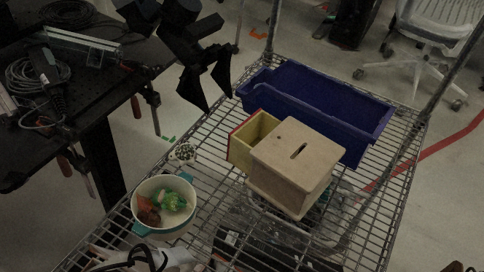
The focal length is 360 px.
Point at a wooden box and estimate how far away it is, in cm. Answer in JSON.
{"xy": [266, 154], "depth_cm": 73.7}
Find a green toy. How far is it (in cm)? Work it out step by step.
Pixel: (173, 204)
Endpoints: (153, 194), (186, 205)
Apparent span = sqrt((186 - 153)^2 + (205 - 194)^2) = 35 px
Physical span: about 7.2 cm
Depth = focal length * physical span / apparent span = 360 * 7.2 / 35 = 74.1 cm
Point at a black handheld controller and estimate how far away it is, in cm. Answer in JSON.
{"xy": [47, 75], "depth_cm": 85.6}
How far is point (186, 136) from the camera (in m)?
0.904
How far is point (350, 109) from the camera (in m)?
0.900
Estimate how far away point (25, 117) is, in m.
0.814
